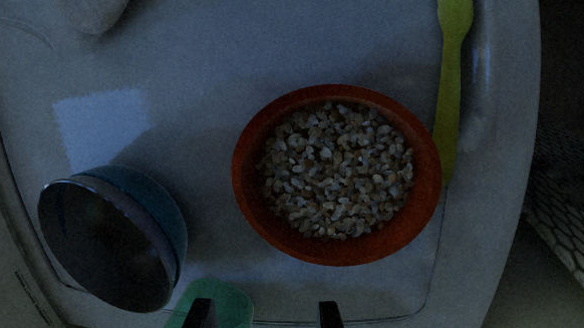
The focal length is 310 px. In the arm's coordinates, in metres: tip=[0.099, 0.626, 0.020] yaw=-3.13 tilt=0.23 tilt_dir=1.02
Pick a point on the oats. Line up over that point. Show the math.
Oats: at (306, 180)
Where the gripper would land: (290, 209)
Error right in the picture ~ 0.009 m
Error up in the picture ~ 0.022 m
Picture right, in the arm's axes = (cos(yaw), sin(yaw)) = (cos(-3.13), sin(-3.13)) = (-1.000, -0.012)
Picture up, in the arm's axes = (-sin(yaw), cos(yaw)) = (0.012, -1.000)
Move = error right * picture right + error up * picture up = 0.009 * (-1.000, -0.012) + 0.022 * (0.012, -1.000) = (-0.009, -0.022) m
Target = tip + move = (0.099, 0.626) + (-0.009, -0.022) = (0.090, 0.604) m
Distance to move = sqrt((-0.009)**2 + (-0.022)**2) = 0.024 m
Lined up already (within 0.02 m)? 0.024 >= 0.02, so no
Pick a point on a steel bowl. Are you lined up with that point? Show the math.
Steel bowl: at (128, 261)
Where the gripper would land: (290, 209)
Error right in the picture ~ -0.138 m
Error up in the picture ~ -0.074 m
Picture right, in the arm's axes = (cos(yaw), sin(yaw)) = (cos(-3.13), sin(-3.13)) = (-1.000, -0.012)
Picture up, in the arm's axes = (-sin(yaw), cos(yaw)) = (0.012, -1.000)
Move = error right * picture right + error up * picture up = -0.138 * (-1.000, -0.012) + (-0.074) * (0.012, -1.000) = (0.137, 0.076) m
Target = tip + move = (0.099, 0.626) + (0.137, 0.076) = (0.236, 0.702) m
Distance to move = sqrt(0.137**2 + 0.076**2) = 0.157 m
Lined up (within 0.02 m)? 0.157 >= 0.02, so no
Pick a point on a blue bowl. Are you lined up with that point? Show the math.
Blue bowl: at (154, 204)
Where the gripper would land: (290, 209)
Error right in the picture ~ -0.086 m
Error up in the picture ~ 0.001 m
Picture right, in the arm's axes = (cos(yaw), sin(yaw)) = (cos(-3.13), sin(-3.13)) = (-1.000, -0.012)
Picture up, in the arm's axes = (-sin(yaw), cos(yaw)) = (0.012, -1.000)
Move = error right * picture right + error up * picture up = -0.086 * (-1.000, -0.012) + 0.001 * (0.012, -1.000) = (0.086, 0.000) m
Target = tip + move = (0.099, 0.626) + (0.086, 0.000) = (0.185, 0.626) m
Distance to move = sqrt(0.086**2 + 0.000**2) = 0.086 m
Lined up (within 0.02 m)? 0.086 >= 0.02, so no
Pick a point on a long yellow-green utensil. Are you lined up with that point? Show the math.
Long yellow-green utensil: at (448, 108)
Where the gripper would land: (290, 209)
Error right in the picture ~ 0.100 m
Error up in the picture ~ 0.061 m
Picture right, in the arm's axes = (cos(yaw), sin(yaw)) = (cos(-3.13), sin(-3.13)) = (-1.000, -0.012)
Picture up, in the arm's axes = (-sin(yaw), cos(yaw)) = (0.012, -1.000)
Move = error right * picture right + error up * picture up = 0.100 * (-1.000, -0.012) + 0.061 * (0.012, -1.000) = (-0.099, -0.062) m
Target = tip + move = (0.099, 0.626) + (-0.099, -0.062) = (0.000, 0.564) m
Distance to move = sqrt((-0.099)**2 + (-0.062)**2) = 0.117 m
Lined up (within 0.02 m)? 0.117 >= 0.02, so no
